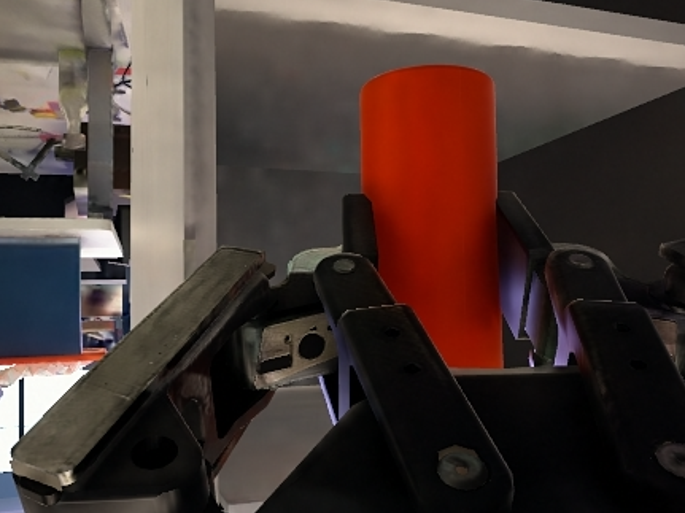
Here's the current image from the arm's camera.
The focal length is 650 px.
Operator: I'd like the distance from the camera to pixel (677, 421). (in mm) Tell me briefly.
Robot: 82 millimeters from the camera.
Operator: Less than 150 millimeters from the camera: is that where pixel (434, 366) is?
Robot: Yes.
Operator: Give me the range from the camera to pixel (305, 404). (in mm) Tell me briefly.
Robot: Estimated at 359 millimeters.
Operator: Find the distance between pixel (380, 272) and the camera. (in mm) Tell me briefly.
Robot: Around 156 millimeters.
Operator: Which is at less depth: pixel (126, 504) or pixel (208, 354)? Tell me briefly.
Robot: The closer one is pixel (126, 504).
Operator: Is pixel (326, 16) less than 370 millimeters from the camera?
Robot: Yes.
